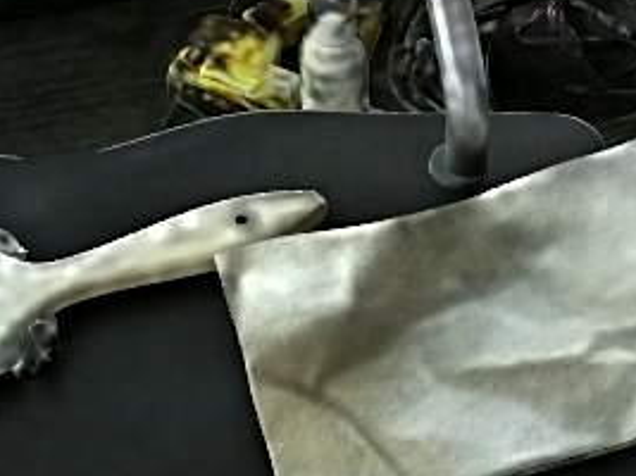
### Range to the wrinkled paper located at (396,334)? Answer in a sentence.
I'd say 548 mm.

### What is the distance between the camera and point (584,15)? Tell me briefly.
Around 1660 mm.

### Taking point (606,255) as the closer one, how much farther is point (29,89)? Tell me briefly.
Close to 1073 mm.

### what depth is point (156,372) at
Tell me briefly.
550 mm or so.

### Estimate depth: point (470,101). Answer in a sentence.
Its depth is about 572 mm.

